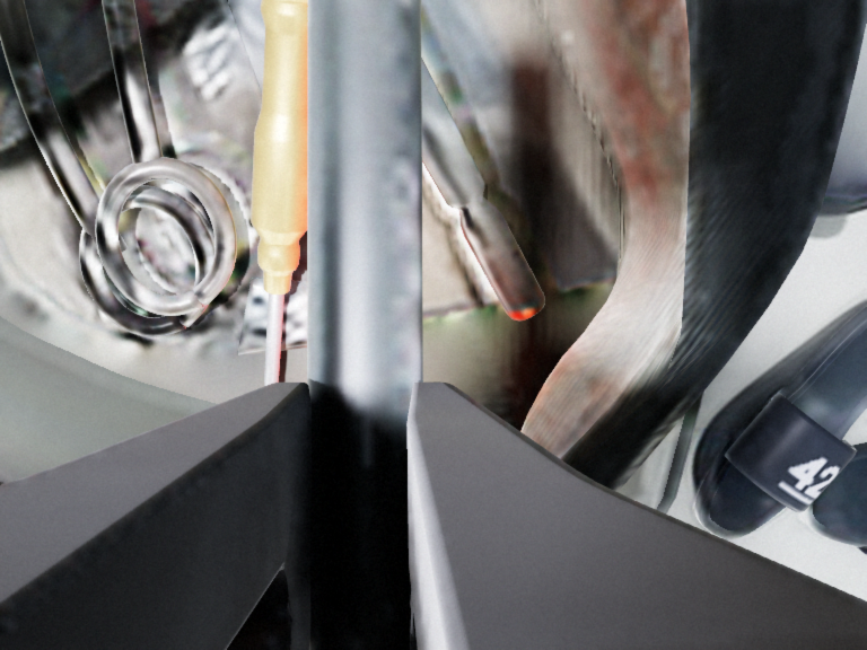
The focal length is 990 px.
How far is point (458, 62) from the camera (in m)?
0.175
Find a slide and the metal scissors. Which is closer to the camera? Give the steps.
Slide: at (803, 441), depth ≈ 86.8 cm
Metal scissors: at (15, 25), depth ≈ 15.7 cm
Compare the depths: 15.7 < 86.8
Closer: metal scissors
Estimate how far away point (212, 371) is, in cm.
18.9
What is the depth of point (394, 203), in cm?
7.2
